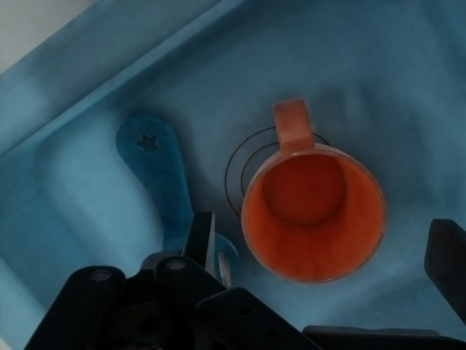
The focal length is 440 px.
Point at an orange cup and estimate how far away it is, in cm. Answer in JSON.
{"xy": [302, 224], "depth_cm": 21.9}
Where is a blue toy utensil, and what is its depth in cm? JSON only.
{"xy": [172, 189], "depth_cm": 21.2}
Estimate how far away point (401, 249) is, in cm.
22.4
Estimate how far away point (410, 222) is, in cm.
21.9
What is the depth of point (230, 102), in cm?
20.2
